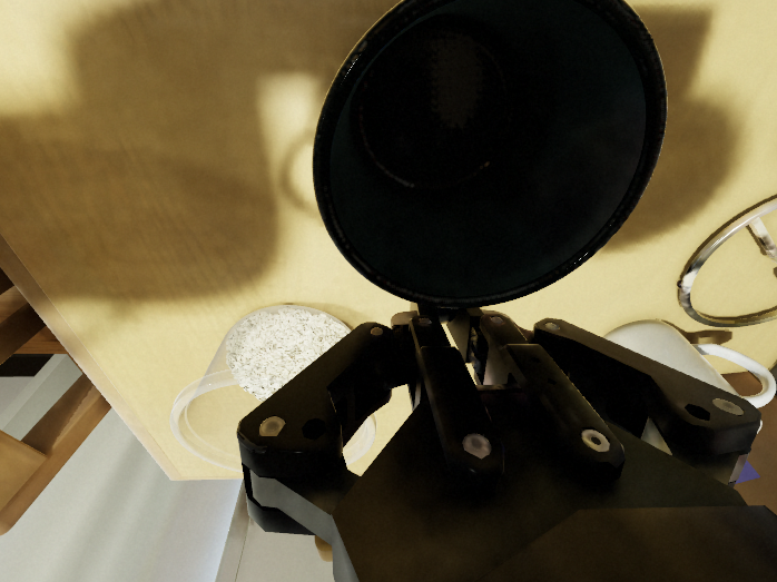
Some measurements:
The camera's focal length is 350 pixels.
> So is the metal holder stand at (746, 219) left of the fingers, or right of them? Tell me briefly.
Going by the photo, right.
> tell me up or down in the wrist image to point at the metal holder stand
Tell me briefly.
Up, toward the metal holder stand.
> Along the approach vector, what's the offset from the TCP to the metal holder stand? Tell me briefly.
Around 5.0 cm to go.
